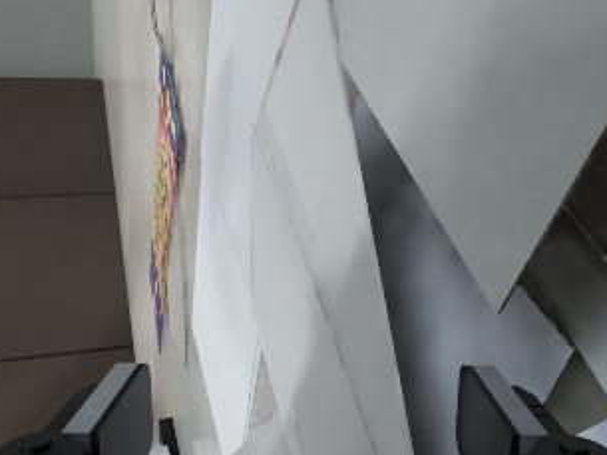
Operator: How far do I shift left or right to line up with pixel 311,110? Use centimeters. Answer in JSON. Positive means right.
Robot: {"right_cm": 0.2}
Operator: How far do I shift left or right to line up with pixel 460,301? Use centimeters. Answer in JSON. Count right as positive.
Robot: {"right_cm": 4.2}
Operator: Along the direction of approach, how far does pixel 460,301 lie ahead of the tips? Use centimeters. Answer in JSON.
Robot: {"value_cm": 2.6}
